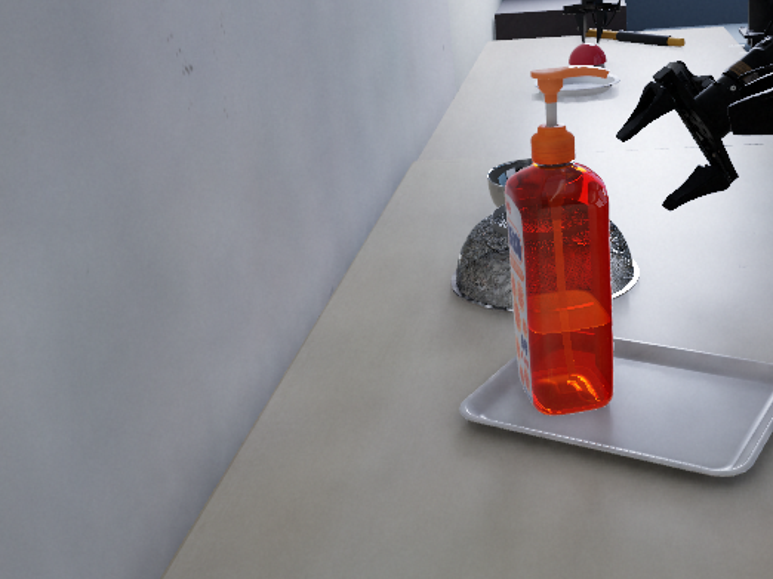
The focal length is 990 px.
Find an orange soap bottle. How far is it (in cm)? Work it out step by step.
Position in the image: (578, 240)
Endpoints: (556, 68), (561, 414)
Size in the image = √((561 - 556)² + (414 - 68)²) = 346 px
Real size ≈ 28.6 cm
Distance from the camera = focal length × real size / size in the image = 990 × 28.6 / 346 = 81.8 cm
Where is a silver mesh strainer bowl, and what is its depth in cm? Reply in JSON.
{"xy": [487, 225], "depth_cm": 113.4}
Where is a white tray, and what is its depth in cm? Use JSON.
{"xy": [724, 400], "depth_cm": 85.8}
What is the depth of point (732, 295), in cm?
107.3
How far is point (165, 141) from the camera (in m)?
0.73
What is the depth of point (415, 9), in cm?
177.9
